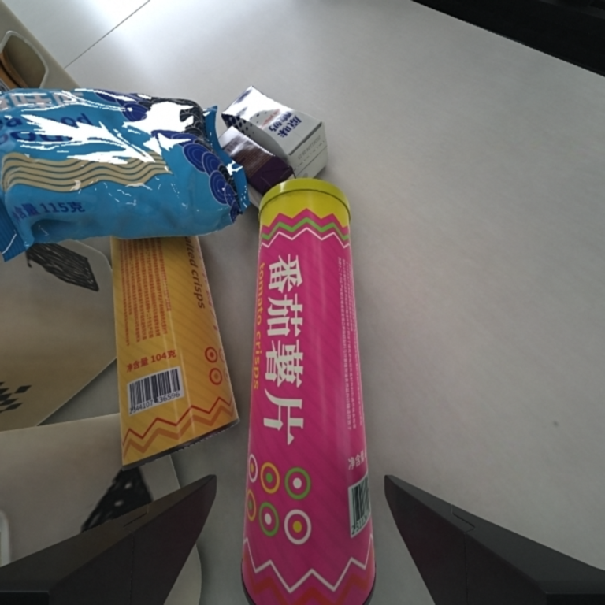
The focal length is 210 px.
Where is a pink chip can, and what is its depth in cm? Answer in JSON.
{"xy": [288, 520], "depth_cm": 8.9}
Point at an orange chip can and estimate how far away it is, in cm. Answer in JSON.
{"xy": [171, 305], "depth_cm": 14.4}
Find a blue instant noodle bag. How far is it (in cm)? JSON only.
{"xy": [126, 164], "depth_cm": 12.5}
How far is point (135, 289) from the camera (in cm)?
14.3
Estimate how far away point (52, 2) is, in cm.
60.1
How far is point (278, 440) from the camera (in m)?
0.098
